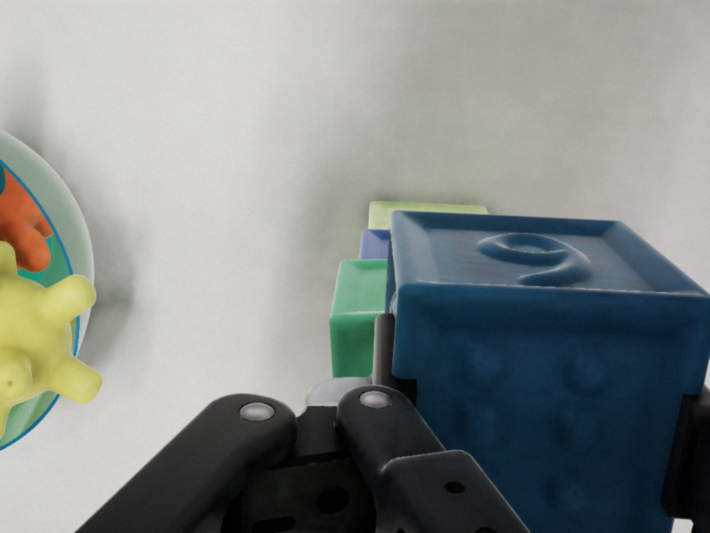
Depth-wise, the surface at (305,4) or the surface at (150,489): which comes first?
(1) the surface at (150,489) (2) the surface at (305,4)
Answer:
1
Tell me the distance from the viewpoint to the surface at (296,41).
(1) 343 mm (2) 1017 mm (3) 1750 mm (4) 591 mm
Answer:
1
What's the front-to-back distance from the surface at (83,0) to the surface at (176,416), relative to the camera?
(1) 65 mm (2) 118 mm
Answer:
1
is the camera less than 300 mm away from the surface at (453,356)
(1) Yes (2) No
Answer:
1
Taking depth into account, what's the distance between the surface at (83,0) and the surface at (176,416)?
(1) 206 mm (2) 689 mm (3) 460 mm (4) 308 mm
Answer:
1
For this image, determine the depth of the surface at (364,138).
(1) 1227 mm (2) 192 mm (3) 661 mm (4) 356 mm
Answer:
4
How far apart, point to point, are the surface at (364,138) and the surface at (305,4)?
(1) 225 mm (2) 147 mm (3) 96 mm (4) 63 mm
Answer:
4
